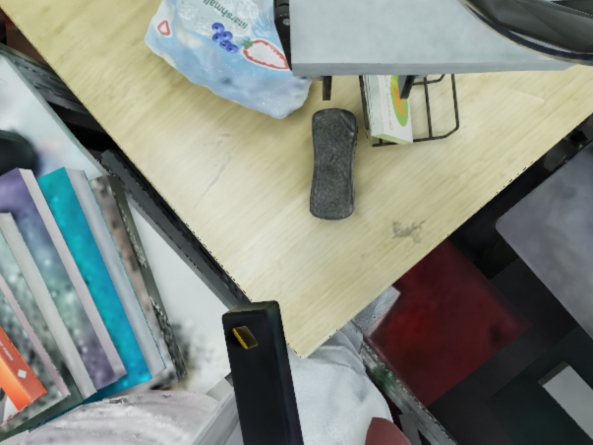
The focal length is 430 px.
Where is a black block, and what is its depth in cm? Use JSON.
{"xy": [334, 193], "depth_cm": 49.2}
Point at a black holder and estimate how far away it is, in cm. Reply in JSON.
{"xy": [426, 139], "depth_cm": 50.8}
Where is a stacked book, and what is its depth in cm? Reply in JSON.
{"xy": [31, 293], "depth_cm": 48.4}
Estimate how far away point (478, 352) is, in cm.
125.2
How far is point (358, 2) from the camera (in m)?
0.183
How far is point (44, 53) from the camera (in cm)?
54.5
